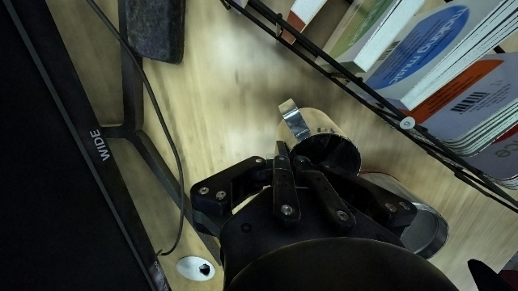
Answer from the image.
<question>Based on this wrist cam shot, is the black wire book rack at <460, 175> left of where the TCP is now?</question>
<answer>nope</answer>
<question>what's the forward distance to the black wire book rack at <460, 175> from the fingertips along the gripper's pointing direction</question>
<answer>The black wire book rack at <460, 175> is 1.3cm ahead.</answer>
